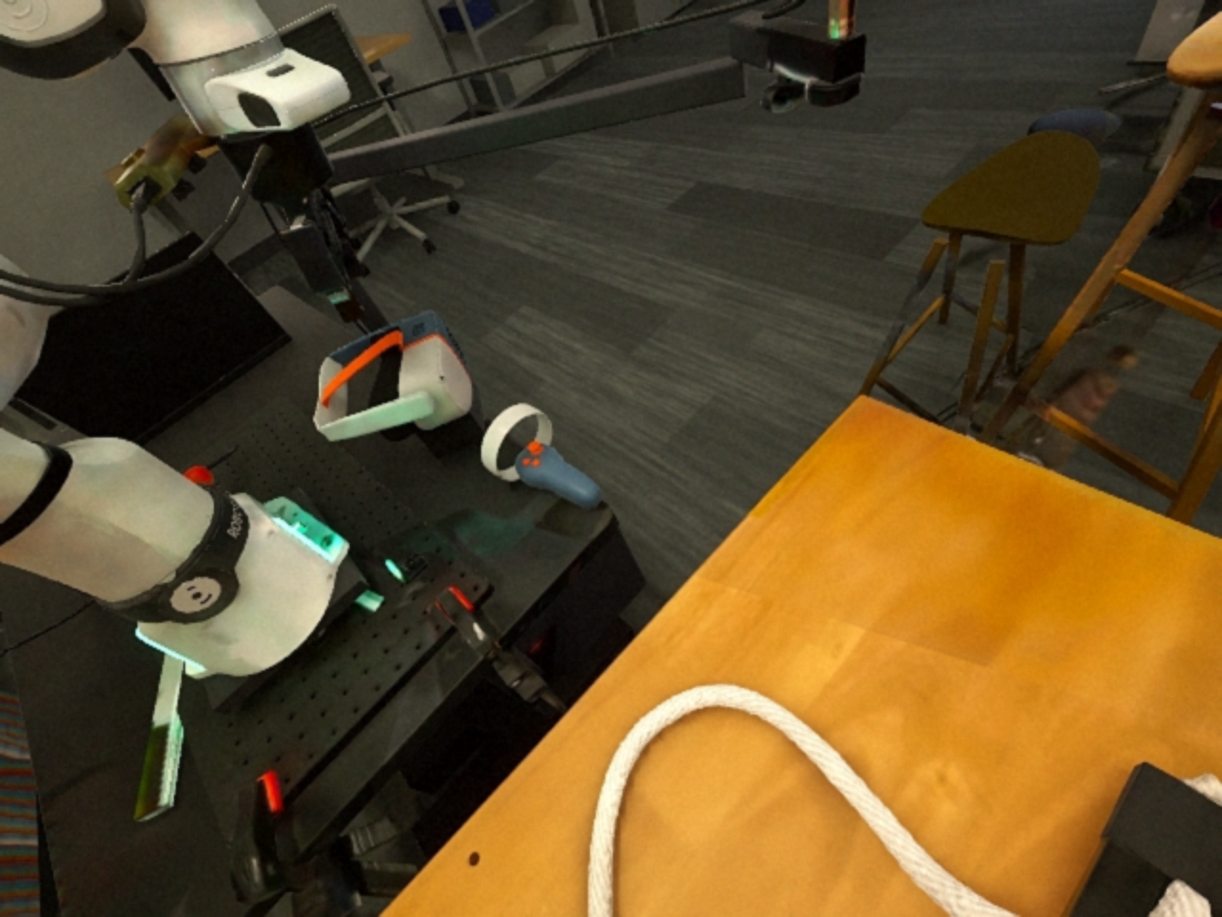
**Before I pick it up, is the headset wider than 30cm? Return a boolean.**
False

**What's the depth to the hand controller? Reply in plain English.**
I'd say 61.6cm.

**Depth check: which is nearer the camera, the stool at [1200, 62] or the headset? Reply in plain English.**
It looks like the headset is nearer.

